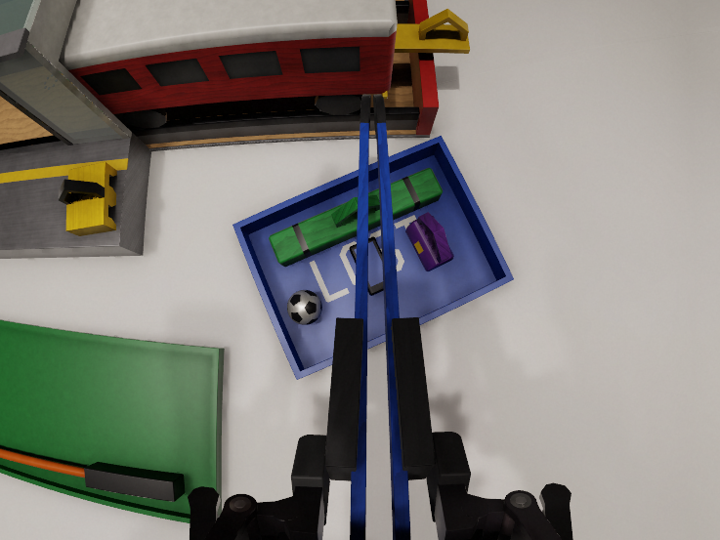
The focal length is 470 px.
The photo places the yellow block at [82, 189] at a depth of 24.9 centimeters.
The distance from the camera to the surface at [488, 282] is 30.6 centimeters.
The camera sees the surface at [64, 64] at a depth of 20.3 centimeters.
